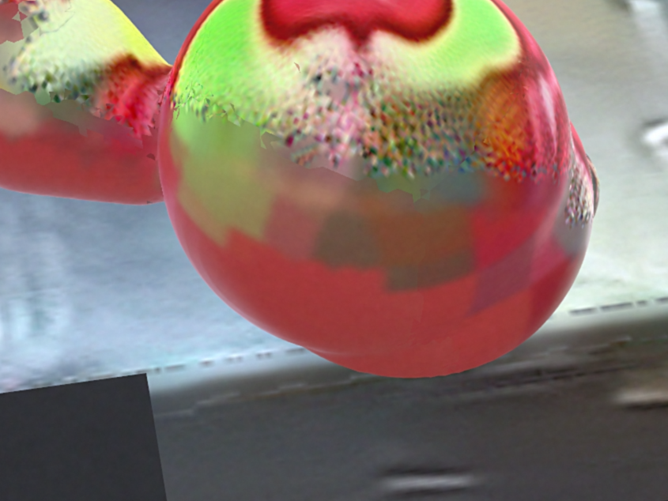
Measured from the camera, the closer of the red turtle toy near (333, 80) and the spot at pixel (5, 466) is the spot at pixel (5, 466).
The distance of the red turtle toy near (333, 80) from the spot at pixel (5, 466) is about 17.9 cm.
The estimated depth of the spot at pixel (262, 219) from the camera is 33.0 cm.
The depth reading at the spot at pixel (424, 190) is 32.5 cm.
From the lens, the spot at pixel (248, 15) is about 33.7 cm away.
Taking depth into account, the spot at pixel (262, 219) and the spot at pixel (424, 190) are 2.9 cm apart.
